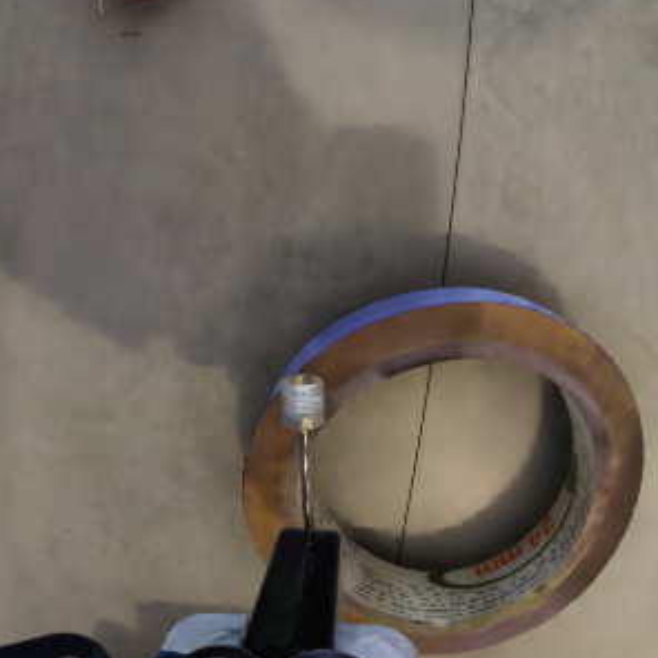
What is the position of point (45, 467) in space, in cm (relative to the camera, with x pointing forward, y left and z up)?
(15.5, 8.8, -4.8)

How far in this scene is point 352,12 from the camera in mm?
126

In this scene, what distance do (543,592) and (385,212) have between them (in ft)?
0.354

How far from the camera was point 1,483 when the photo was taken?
158 mm

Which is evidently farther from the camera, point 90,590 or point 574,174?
point 90,590

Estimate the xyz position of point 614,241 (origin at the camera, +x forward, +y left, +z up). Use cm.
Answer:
(13.4, -7.8, 2.1)

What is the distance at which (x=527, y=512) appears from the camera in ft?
0.489

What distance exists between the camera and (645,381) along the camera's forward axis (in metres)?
0.141

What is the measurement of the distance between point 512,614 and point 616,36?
161 mm

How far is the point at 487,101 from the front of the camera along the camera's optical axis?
12.9 centimetres

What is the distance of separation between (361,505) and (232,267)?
75 mm

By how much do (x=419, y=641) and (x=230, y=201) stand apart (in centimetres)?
12.7

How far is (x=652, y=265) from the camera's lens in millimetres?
134

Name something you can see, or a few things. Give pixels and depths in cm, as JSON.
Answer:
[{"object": "ribbed cylinder", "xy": [294, 394], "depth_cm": 9.3}]

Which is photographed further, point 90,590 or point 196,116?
point 90,590

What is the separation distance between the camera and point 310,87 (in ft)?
0.429

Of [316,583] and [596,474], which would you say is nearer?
[316,583]

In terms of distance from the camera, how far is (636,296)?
13.6 centimetres
